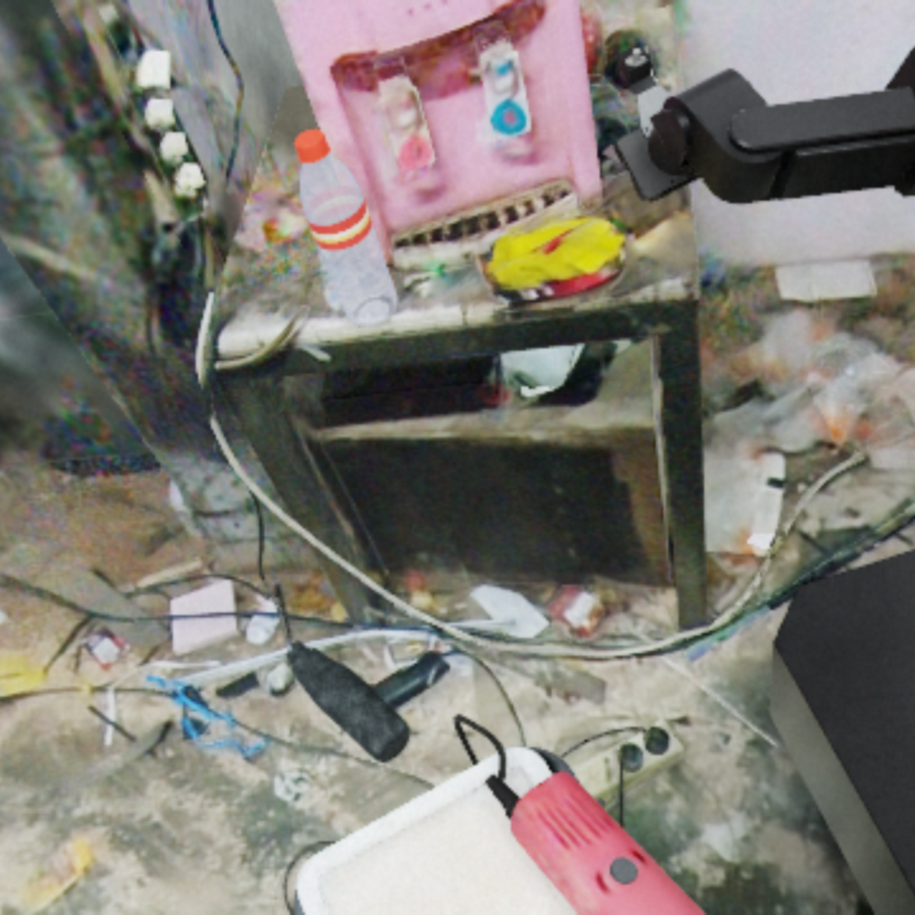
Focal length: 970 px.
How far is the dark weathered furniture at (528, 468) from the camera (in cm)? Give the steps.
Actual span: about 47.5 cm
Opposite edges: (340, 479), (663, 461)
Span in the image = sqrt((663 - 340)^2 + (479 - 461)^2) = 324 px
Distance from the camera = focal length * actual span / span in the image = 970 * 47.5 / 324 = 142.2 cm
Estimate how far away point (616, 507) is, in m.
1.408
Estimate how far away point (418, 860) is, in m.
0.724
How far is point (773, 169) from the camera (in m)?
0.828
